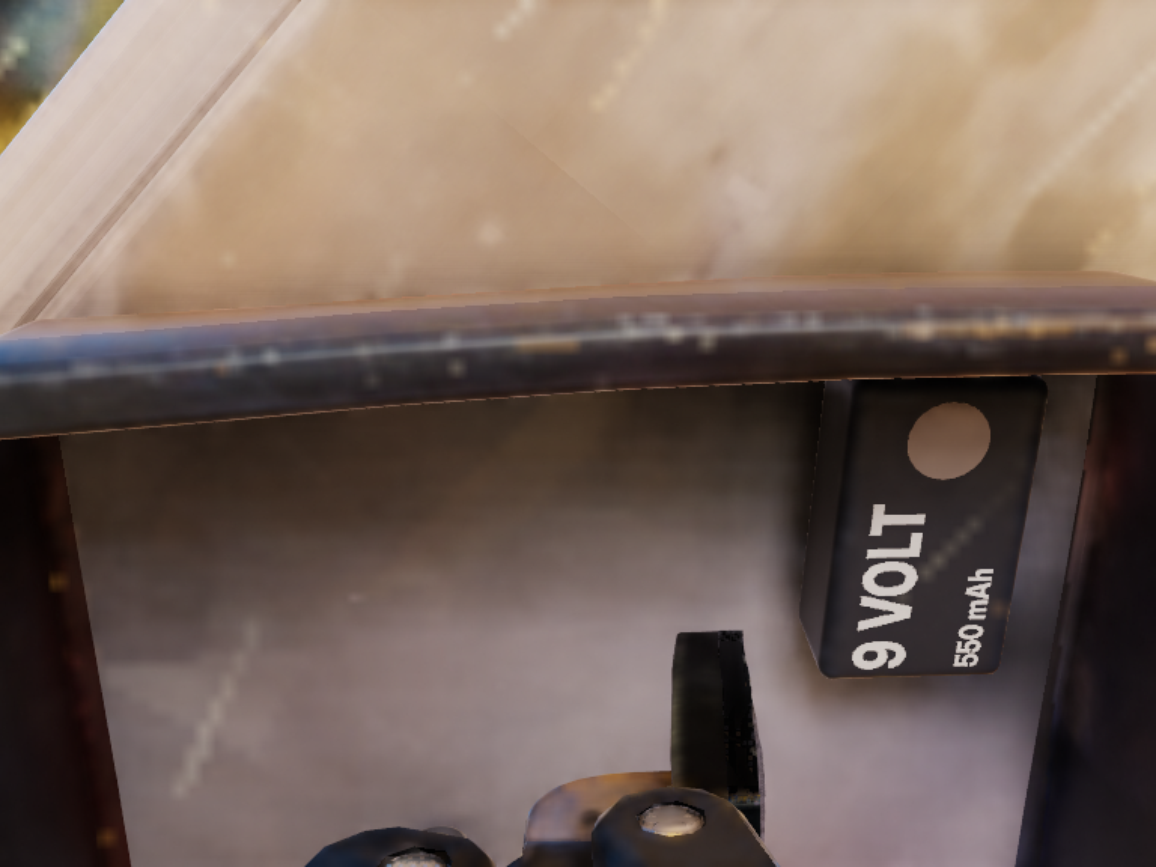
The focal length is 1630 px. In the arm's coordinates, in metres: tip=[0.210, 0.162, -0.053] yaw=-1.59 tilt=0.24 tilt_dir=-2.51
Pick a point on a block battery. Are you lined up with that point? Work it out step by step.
Block battery: at (926, 565)
Where the gripper would land: (863, 503)
Gap right in the picture ≈ 0.009 m
Gap up in the picture ≈ -0.010 m
Picture right, in the arm's axes = (cos(yaw), sin(yaw)) = (cos(-1.59), sin(-1.59)) = (-0.019, -1.000)
Picture up, in the arm's axes = (-sin(yaw), cos(yaw)) = (1.000, -0.019)
Move = gap right * picture right + gap up * picture up = 0.009 * (-0.019, -1.000) + (-0.010) * (1.000, -0.019) = (-0.010, -0.009) m
Target = tip + move = (0.210, 0.162) + (-0.010, -0.009) = (0.200, 0.153) m
Distance to move = sqrt((-0.010)^2 + (-0.009)^2) = 0.013 m
Lined up (within 0.02 m)? 0.013 < 0.02, so yes
